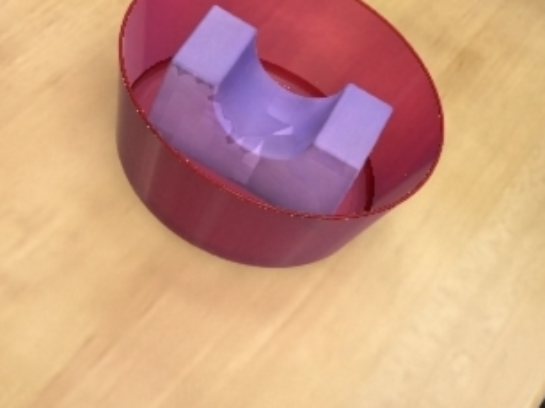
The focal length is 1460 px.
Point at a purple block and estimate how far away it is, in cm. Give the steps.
Position in the image: (260, 135)
Opposite edges: (170, 62), (359, 171)
Span in the image = sqrt((359 - 170)^2 + (171 - 62)^2) = 218 px
Actual span: about 7.5 cm
Depth = focal length * actual span / span in the image = 1460 * 7.5 / 218 = 50.2 cm
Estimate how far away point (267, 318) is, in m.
0.491
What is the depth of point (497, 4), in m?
0.654
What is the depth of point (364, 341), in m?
0.499
